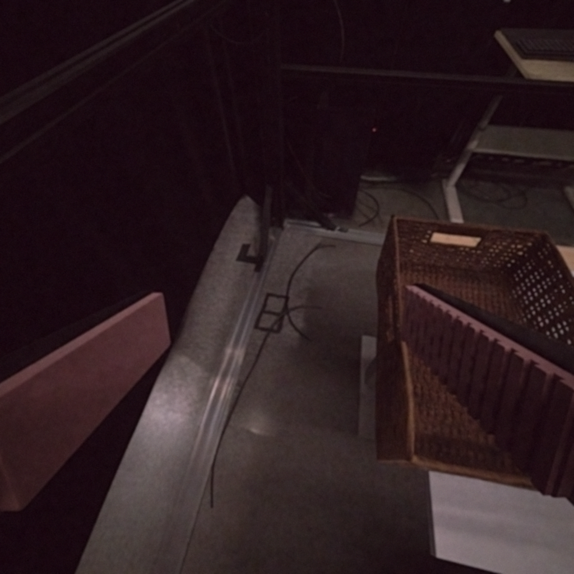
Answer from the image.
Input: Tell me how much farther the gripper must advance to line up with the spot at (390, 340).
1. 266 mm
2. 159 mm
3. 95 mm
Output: 1. 266 mm
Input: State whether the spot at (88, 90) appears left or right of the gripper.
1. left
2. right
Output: 1. left
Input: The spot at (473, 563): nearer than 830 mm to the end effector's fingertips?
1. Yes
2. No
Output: 1. Yes
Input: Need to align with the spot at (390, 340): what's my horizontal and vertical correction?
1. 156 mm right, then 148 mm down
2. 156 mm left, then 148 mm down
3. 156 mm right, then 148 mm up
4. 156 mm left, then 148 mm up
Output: 1. 156 mm right, then 148 mm down
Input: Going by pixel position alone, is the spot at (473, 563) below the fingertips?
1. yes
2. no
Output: 1. yes
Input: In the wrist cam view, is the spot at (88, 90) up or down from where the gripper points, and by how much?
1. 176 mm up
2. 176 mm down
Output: 1. 176 mm up
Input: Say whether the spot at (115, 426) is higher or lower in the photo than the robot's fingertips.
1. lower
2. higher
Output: 1. lower
